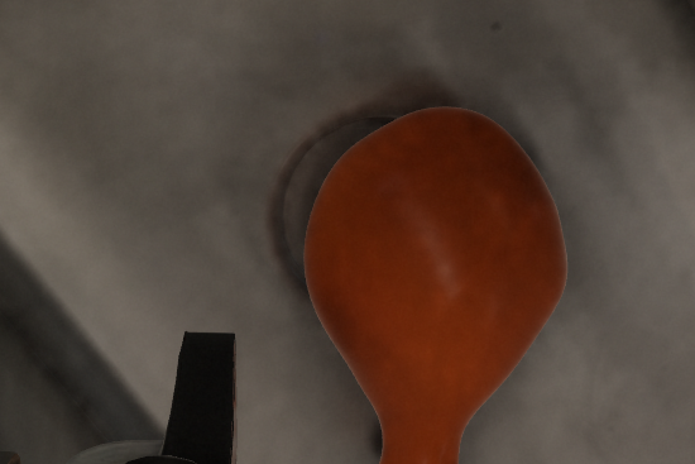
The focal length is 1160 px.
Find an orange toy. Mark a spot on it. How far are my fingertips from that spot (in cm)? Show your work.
Where the fingertips would meet: pixel (461, 365), depth ≈ 16.4 cm
Orange toy: pixel (425, 268), depth ≈ 19.4 cm
Ahead = object depth − fingertip depth = 19.4 − 16.4 = 3.0 cm
Right of the fingertips ≈ 0.0 cm
Down from the fingertips ≈ -1.1 cm
Total distance = √(ahead² + right² + down²) = √(3.0² + 0.0² + (-1.1)²) = 3.2 cm
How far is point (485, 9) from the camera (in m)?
0.212
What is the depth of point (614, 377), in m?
0.237
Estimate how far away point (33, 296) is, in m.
0.213
